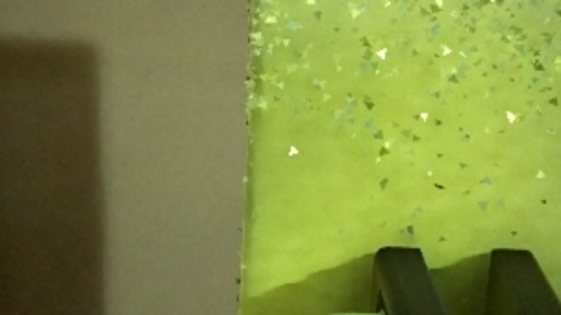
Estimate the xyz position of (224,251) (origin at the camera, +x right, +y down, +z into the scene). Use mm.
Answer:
(-18, 30, 331)

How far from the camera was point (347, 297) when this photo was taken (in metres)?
0.162

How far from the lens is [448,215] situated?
0.517 feet

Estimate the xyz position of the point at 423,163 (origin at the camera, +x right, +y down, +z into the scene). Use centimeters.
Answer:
(2.2, 0.1, 15.5)

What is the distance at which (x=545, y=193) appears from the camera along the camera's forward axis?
15.6 centimetres

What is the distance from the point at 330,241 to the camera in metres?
0.159

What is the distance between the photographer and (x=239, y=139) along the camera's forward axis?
1.044 ft

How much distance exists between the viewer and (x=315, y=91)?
150mm

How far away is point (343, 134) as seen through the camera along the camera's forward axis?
15.3cm

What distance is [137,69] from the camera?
12.15 inches

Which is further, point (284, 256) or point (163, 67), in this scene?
point (163, 67)

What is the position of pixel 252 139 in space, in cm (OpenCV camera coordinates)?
(-0.4, -0.3, 15.3)

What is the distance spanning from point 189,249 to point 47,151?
0.055 meters

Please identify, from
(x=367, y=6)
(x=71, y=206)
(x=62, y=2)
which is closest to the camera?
(x=367, y=6)

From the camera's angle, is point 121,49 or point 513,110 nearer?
point 513,110

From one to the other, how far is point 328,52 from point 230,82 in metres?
0.165

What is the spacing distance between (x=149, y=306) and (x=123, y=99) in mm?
71

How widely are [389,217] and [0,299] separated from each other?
0.207 meters

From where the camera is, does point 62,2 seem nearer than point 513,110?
No

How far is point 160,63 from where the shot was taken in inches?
12.14

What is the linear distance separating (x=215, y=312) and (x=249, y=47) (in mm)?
90

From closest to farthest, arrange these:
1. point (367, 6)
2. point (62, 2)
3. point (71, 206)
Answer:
point (367, 6), point (62, 2), point (71, 206)
